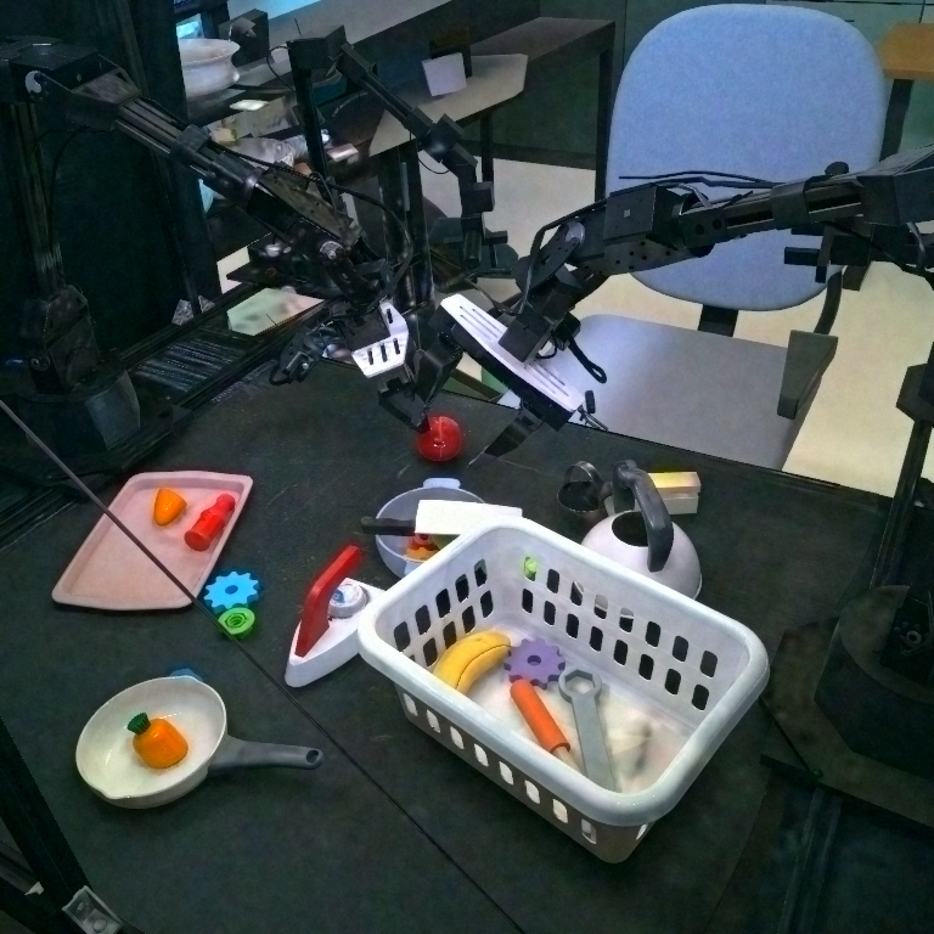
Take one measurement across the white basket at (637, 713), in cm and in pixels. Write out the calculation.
Actual span ≈ 19.7 cm
Edge pixels: (477, 769), (624, 566)
Span in pixels = √((624 − 477)² + (769 − 566)²) = 251 px
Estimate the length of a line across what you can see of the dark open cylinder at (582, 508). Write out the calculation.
Actual span ≈ 8.0 cm
Edge pixels: (582, 461), (582, 536)
Span in pixels = 536 − 461 = 75 px
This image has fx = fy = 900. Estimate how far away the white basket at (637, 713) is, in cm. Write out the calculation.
Depth = focal length × actual span ÷ span in pixels = 900 × 19.7 ÷ 251 = 70.6 cm
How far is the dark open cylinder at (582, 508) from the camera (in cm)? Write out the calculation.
Depth = focal length × actual span ÷ span in pixels = 900 × 8.0 ÷ 75 = 96.0 cm
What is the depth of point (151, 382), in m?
1.257
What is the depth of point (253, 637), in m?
0.845
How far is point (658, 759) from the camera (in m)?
0.710
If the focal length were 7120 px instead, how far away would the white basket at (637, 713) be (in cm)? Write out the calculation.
Depth = focal length × actual span ÷ span in pixels = 7120 × 19.7 ÷ 251 = 558.8 cm
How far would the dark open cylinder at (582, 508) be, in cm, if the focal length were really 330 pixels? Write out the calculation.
Depth = focal length × actual span ÷ span in pixels = 330 × 8.0 ÷ 75 = 35.2 cm
